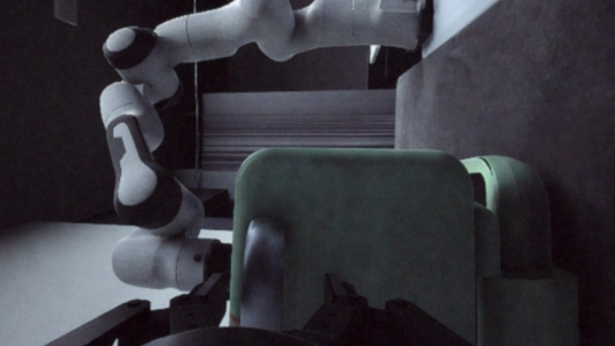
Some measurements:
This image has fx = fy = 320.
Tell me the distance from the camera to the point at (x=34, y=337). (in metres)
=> The camera is 0.974 m from the point at (x=34, y=337).
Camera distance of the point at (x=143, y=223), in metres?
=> It's 0.485 m away.
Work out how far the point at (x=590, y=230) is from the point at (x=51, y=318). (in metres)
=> Close to 1.417 m.
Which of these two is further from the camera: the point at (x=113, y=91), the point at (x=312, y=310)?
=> The more distant is the point at (x=113, y=91).
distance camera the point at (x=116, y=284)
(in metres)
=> It's roughly 1.308 m from the lens.
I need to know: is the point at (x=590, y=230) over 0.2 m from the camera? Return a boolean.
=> true
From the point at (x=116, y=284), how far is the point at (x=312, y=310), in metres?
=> They're about 1.397 m apart.
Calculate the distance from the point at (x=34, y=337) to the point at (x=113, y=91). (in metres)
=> It comes to 0.844 m.
